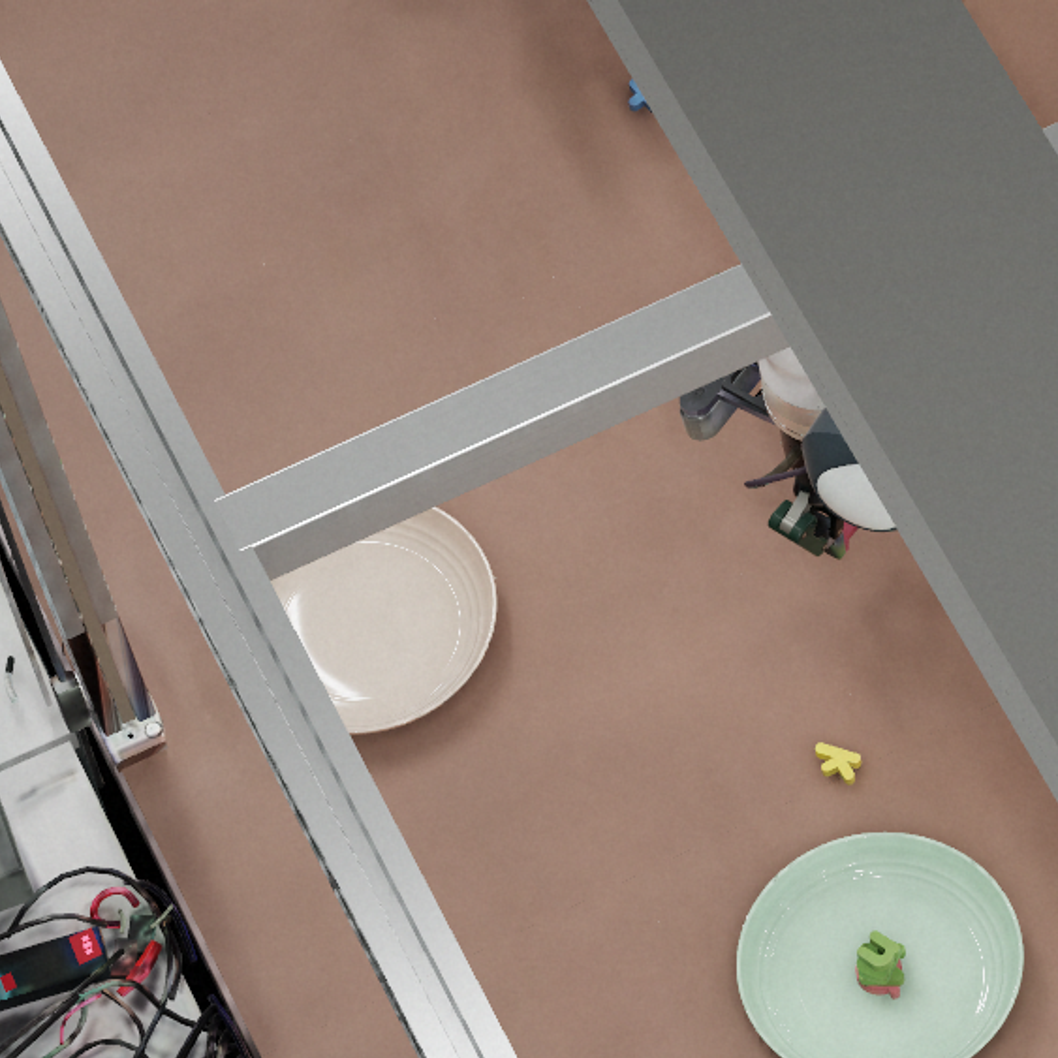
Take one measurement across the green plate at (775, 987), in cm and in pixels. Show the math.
Actual size: about 20.0 cm
Edges: (736, 961), (1024, 961)
Size in pixels = 1024 - 736 = 288 px
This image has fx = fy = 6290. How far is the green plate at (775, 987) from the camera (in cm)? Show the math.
Depth = focal length * actual size / size in pixels = 6290 * 20.0 / 288 = 436.8 cm
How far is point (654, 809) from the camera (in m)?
4.453
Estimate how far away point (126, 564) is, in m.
4.571
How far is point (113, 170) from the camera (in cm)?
473.4
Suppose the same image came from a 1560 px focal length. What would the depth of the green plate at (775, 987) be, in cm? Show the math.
Depth = focal length * actual size / size in pixels = 1560 * 20.0 / 288 = 108.3 cm
